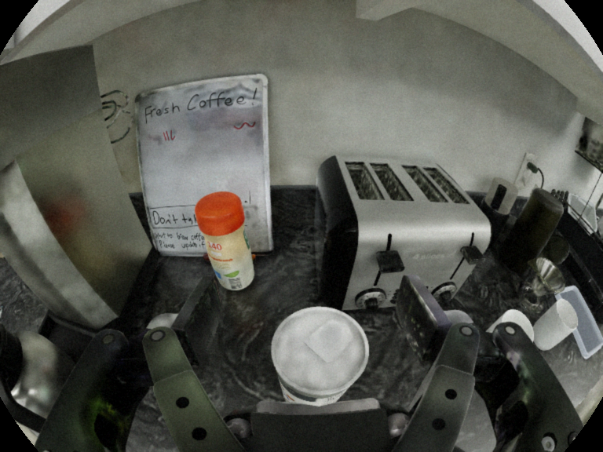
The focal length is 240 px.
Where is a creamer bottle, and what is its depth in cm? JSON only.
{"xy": [238, 274], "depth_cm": 38.8}
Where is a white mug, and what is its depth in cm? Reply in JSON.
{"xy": [544, 338], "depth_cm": 25.5}
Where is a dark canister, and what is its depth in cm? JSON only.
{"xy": [530, 227], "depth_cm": 37.3}
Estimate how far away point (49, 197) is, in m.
0.171
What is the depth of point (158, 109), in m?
0.369
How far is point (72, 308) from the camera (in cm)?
23.0
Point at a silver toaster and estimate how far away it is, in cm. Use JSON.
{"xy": [354, 197], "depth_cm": 32.3}
